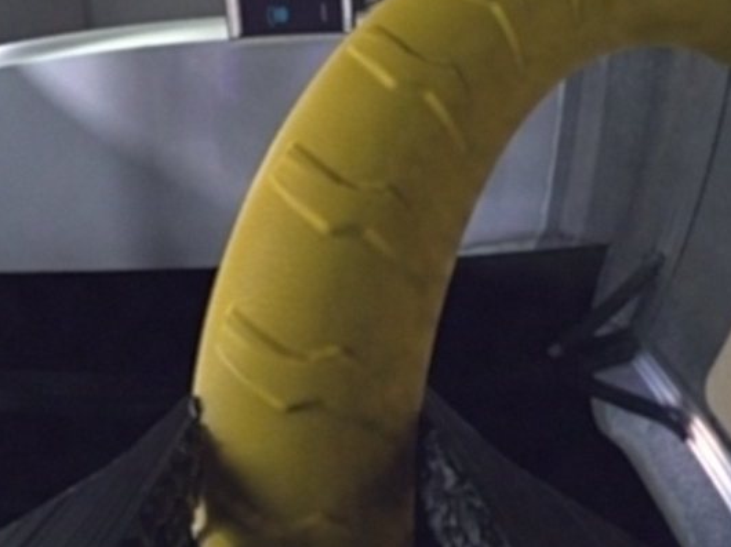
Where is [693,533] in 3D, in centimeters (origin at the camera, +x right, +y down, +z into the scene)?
(92.4, 74.2, 106.2)

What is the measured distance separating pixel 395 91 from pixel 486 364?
1.255m

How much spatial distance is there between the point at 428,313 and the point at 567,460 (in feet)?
4.789

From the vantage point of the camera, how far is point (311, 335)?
0.229 ft

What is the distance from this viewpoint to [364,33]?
8.2 cm

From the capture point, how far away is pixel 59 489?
112.7 centimetres

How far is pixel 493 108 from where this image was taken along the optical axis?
8.3cm

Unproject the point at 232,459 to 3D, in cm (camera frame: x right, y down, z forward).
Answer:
(-1.9, 2.8, 6.9)

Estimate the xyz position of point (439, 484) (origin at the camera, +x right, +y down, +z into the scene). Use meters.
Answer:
(0.011, 0.030, 0.067)

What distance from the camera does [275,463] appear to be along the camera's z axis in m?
0.067

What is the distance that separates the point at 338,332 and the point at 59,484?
58.41 inches

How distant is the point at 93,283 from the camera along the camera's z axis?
1.286 m

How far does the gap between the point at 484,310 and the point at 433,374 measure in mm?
347

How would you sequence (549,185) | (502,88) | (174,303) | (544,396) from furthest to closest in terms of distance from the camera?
1. (549,185)
2. (544,396)
3. (174,303)
4. (502,88)

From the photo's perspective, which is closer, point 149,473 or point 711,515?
point 149,473

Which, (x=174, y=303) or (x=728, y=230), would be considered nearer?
(x=728, y=230)

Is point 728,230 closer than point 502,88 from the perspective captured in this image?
No

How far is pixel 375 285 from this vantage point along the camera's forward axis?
7.3 centimetres

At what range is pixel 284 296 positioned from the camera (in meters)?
0.071

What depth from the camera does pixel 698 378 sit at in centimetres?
110.5

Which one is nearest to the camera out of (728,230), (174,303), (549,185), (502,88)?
(502,88)

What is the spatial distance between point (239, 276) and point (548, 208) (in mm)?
1822

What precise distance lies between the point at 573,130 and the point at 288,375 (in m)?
1.767
